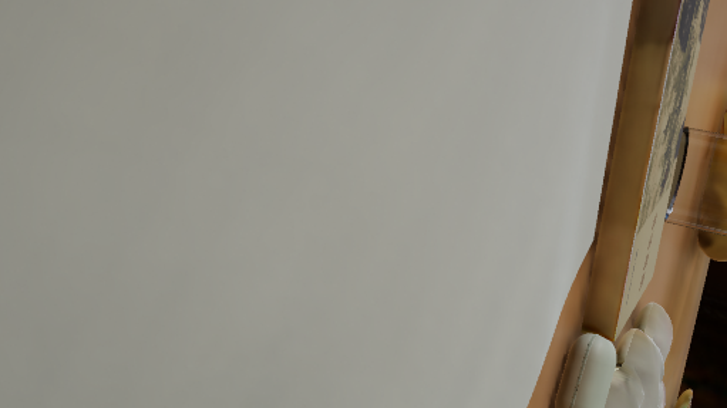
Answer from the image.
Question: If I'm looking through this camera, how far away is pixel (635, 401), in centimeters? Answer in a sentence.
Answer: Seen from the camera, pixel (635, 401) lies at a depth of 61.8 cm.

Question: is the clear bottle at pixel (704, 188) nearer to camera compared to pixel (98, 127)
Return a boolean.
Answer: false

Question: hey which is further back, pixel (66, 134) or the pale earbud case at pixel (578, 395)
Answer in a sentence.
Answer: In this photo, of pixel (66, 134) and the pale earbud case at pixel (578, 395), the more distant one is the pale earbud case at pixel (578, 395).

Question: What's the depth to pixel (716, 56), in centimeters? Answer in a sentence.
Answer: The range from the camera to pixel (716, 56) is 78.7 cm.

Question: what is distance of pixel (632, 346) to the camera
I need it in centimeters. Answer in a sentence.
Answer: The camera sees pixel (632, 346) at a depth of 65.6 cm.

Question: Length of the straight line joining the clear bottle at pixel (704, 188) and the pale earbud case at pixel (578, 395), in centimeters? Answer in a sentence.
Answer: A string stretched from the clear bottle at pixel (704, 188) to the pale earbud case at pixel (578, 395) would measure 21.5 cm.

